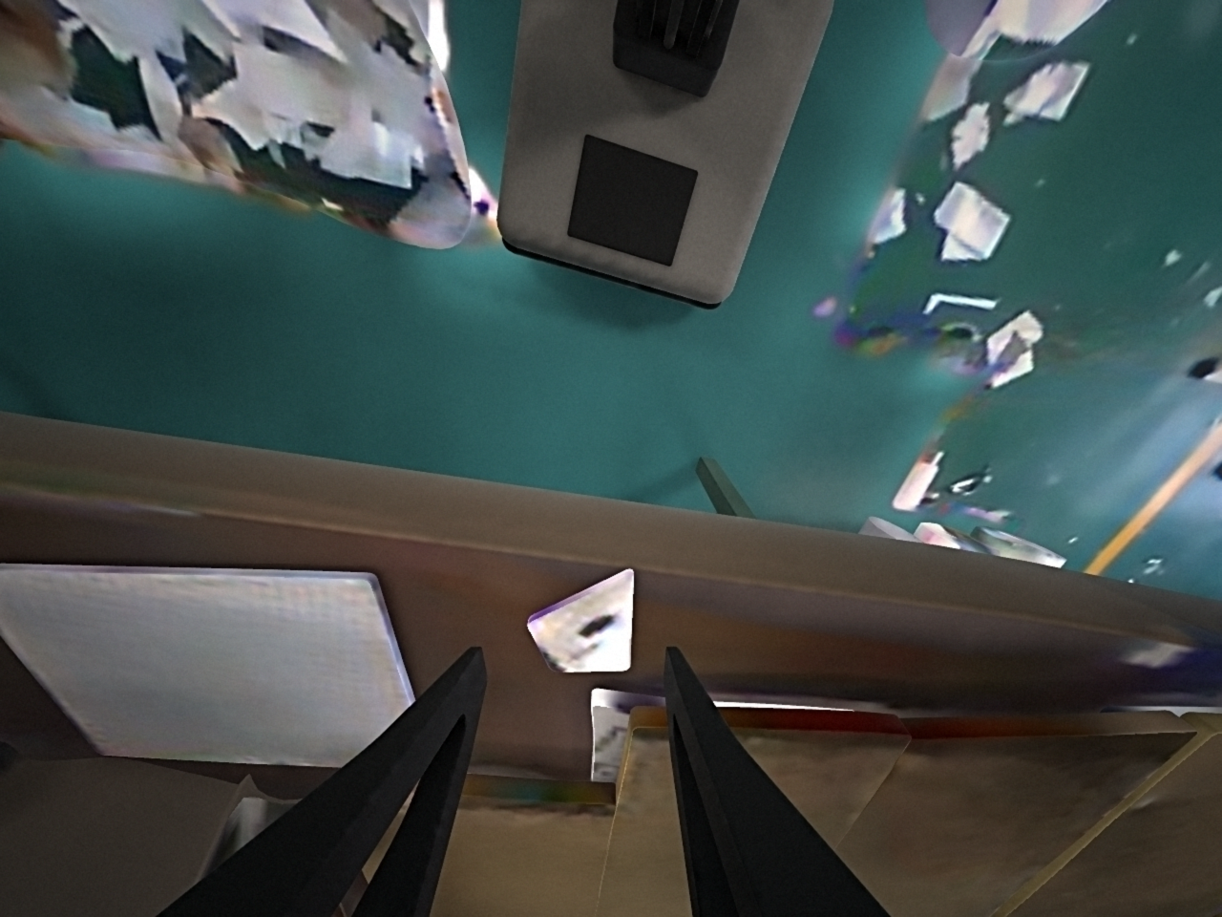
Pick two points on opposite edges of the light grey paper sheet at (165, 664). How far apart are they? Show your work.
Physical size ≈ 12.9 cm
Edge pixels: (20, 660), (405, 671)
Apparent size = √((405 - 20)² + (671 - 660)²) = 385 px
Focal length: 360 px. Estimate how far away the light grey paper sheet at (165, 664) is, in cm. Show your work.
Depth = focal length · physical size / apparent size = 360 · 12.9 / 385 = 12.1 cm
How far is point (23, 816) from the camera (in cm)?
12.6
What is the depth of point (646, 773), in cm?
12.9
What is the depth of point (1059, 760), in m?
0.127
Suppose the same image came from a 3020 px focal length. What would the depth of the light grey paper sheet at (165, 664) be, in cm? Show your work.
Depth = focal length · physical size / apparent size = 3020 · 12.9 / 385 = 101.2 cm
